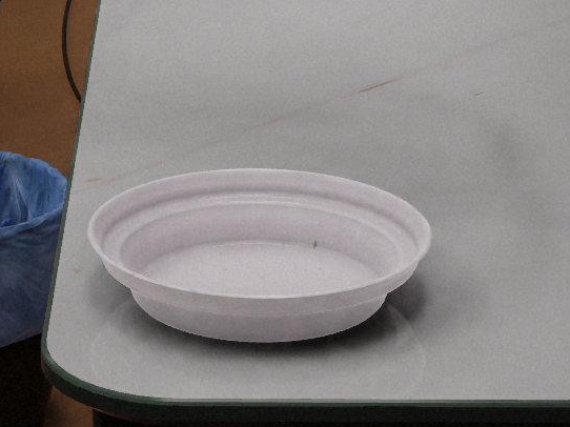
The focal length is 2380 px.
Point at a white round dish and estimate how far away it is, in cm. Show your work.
Pixel: (339, 235)
Opposite edges: (100, 255), (424, 255)
Size in the image = 424 - 100 = 324 px
Actual size: about 8.7 cm
Depth = focal length * actual size / size in the image = 2380 * 8.7 / 324 = 63.9 cm
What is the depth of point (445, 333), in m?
0.621
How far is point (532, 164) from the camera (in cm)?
74.0
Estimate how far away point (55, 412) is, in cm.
227.6
